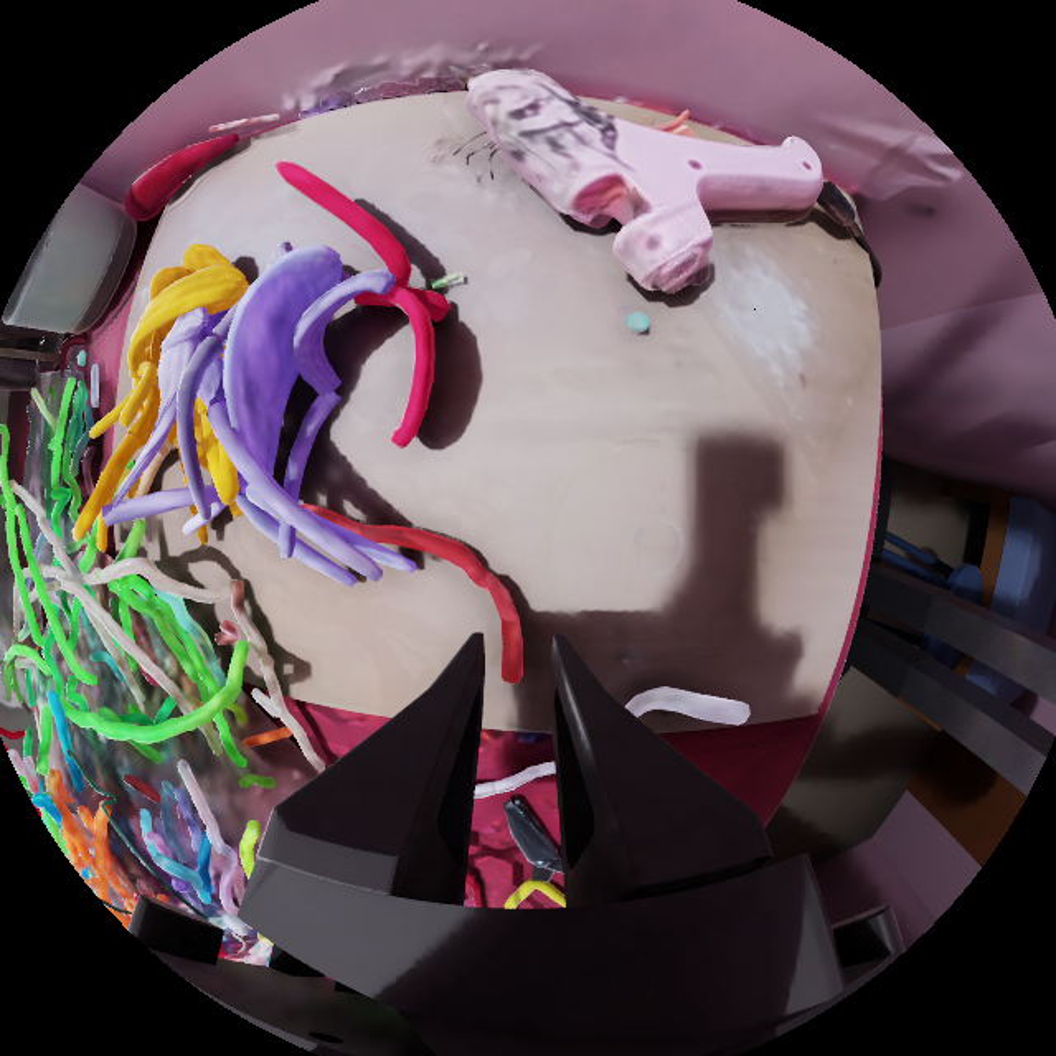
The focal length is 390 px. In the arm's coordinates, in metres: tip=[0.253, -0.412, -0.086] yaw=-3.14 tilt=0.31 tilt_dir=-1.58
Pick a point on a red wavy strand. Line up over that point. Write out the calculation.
Red wavy strand: at (462, 561)
Where the gripper would land: (518, 638)
Offset right in the image: about -0.017 m
Offset up in the image: about 0.023 m
Image right, in the arm's axes = (cos(yaw), sin(yaw)) = (cos(-3.14), sin(-3.14)) = (-1.000, -0.002)
Image up, in the arm's axes = (-sin(yaw), cos(yaw)) = (0.002, -1.000)
Move = offset right * image right + offset up * image up = -0.017 * (-1.000, -0.002) + 0.023 * (0.002, -1.000) = (0.017, -0.023) m
Target = tip + move = (0.253, -0.412) + (0.017, -0.023) = (0.270, -0.435) m
Distance to move = sqrt(0.017^2 + (-0.023)^2) = 0.029 m
Lined up to begin with (within 0.02 m)? 0.029 >= 0.02, so no
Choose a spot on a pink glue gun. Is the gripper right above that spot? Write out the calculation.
Pink glue gun: at (644, 193)
Where the gripper would land: (518, 638)
Offset right in the image: about 0.030 m
Offset up in the image: about 0.130 m
Image right, in the arm's axes = (cos(yaw), sin(yaw)) = (cos(-3.14), sin(-3.14)) = (-1.000, -0.002)
Image up, in the arm's axes = (-sin(yaw), cos(yaw)) = (0.002, -1.000)
Move = offset right * image right + offset up * image up = 0.030 * (-1.000, -0.002) + 0.130 * (0.002, -1.000) = (-0.030, -0.130) m
Target = tip + move = (0.253, -0.412) + (-0.030, -0.130) = (0.223, -0.542) m
Distance to move = sqrt((-0.030)^2 + (-0.130)^2) = 0.133 m
Lined up (within 0.02 m)? 0.133 >= 0.02, so no
